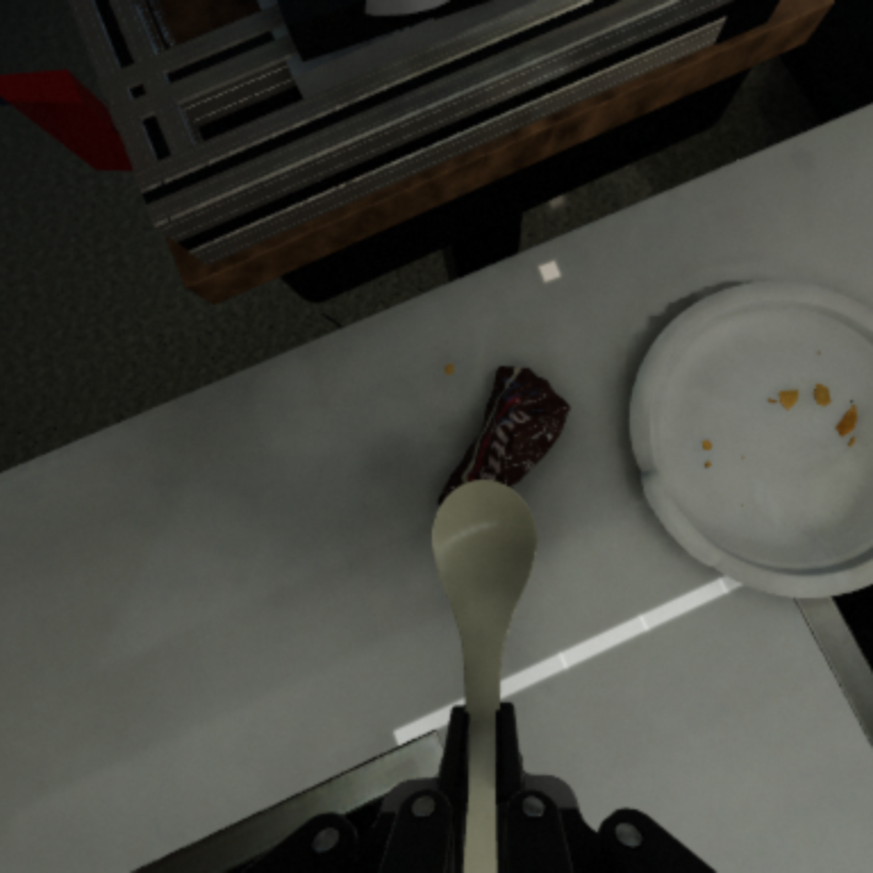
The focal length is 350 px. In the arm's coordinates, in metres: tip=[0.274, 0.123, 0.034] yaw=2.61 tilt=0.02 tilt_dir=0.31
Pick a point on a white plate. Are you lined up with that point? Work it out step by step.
White plate: at (730, 449)
Spot straight below the gripper: (487, 655)
Error right in the image ≈ 0.124 m
Error up in the image ≈ 0.099 m
Image right, in the arm's axes = (cos(yaw), sin(yaw)) = (cos(2.61), sin(2.61)) = (-0.862, 0.507)
Image up, in the arm's axes = (-sin(yaw), cos(yaw)) = (-0.507, -0.862)
Move = error right · image right + error up · image up = 0.124 · (-0.862, 0.507) + 0.099 · (-0.507, -0.862) = (-0.157, -0.022) m
Goal = tip + move = (0.274, 0.123) + (-0.157, -0.022) = (0.117, 0.101) m
Length of the move = √((-0.157)² + (-0.022)²) = 0.159 m
Lined up (within 0.02 m)? 0.159 ≥ 0.02, so no
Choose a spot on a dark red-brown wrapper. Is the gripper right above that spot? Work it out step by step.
Dark red-brown wrapper: at (517, 403)
Spot straight below the gripper: (487, 655)
Error right in the image ≈ 0.016 m
Error up in the image ≈ 0.119 m
Image right, in the arm's axes = (cos(yaw), sin(yaw)) = (cos(2.61), sin(2.61)) = (-0.862, 0.507)
Image up, in the arm's axes = (-sin(yaw), cos(yaw)) = (-0.507, -0.862)
Move = error right · image right + error up · image up = 0.016 · (-0.862, 0.507) + 0.119 · (-0.507, -0.862) = (-0.074, -0.094) m
Goal = tip + move = (0.274, 0.123) + (-0.074, -0.094) = (0.200, 0.029) m
Length of the move = √((-0.074)² + (-0.094)²) = 0.120 m
Lined up (within 0.02 m)? 0.120 ≥ 0.02, so no
